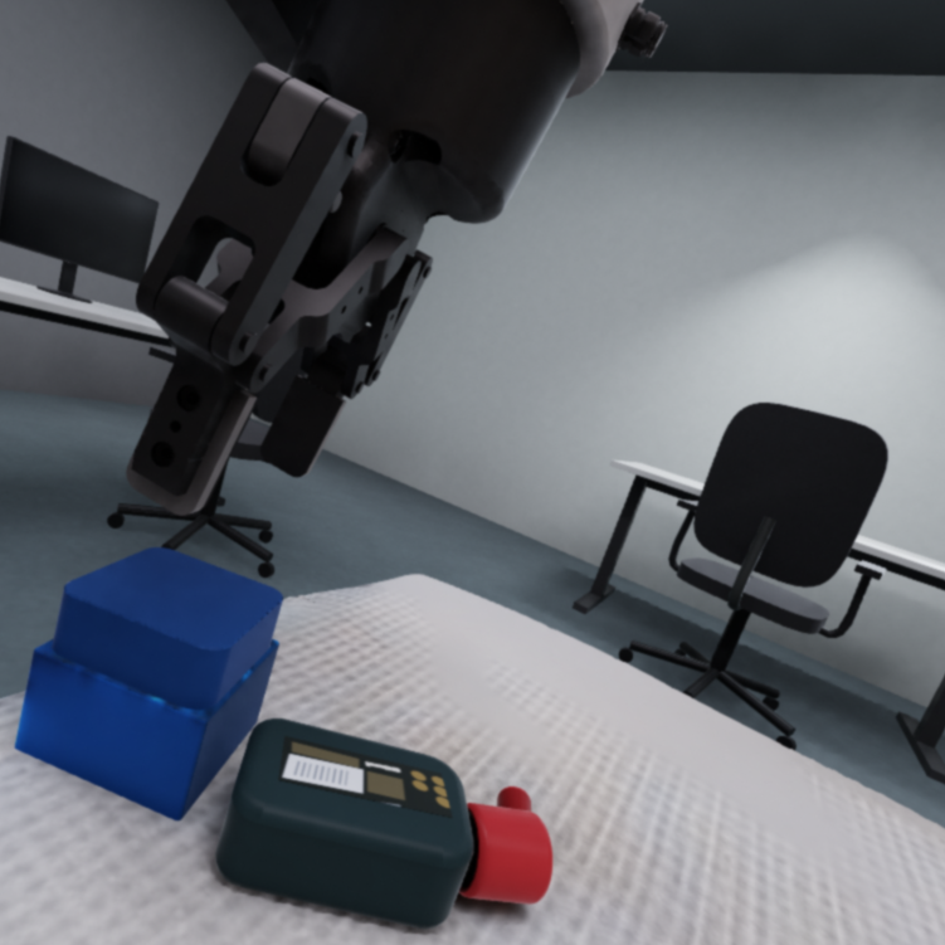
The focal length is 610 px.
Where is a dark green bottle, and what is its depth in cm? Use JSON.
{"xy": [350, 834], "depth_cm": 17.5}
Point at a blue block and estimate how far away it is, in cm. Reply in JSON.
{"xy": [183, 657], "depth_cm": 18.8}
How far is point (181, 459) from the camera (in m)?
0.151
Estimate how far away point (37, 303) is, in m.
1.837
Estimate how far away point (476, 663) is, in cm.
37.2
